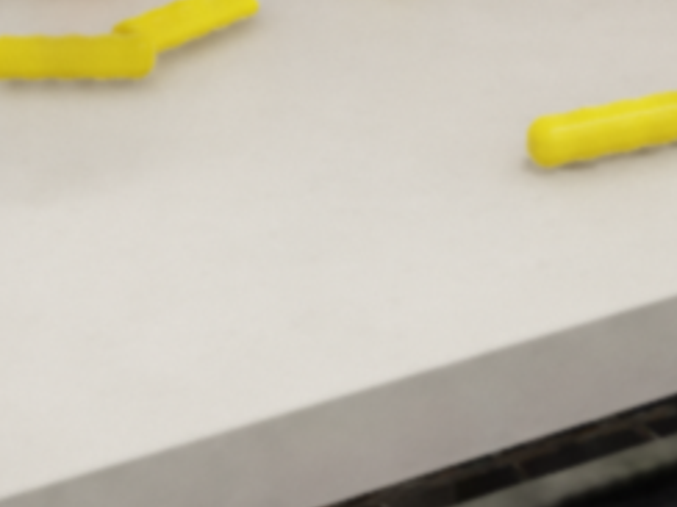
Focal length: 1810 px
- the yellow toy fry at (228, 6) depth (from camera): 559 millimetres
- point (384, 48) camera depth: 540 millimetres
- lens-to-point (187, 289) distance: 410 millimetres
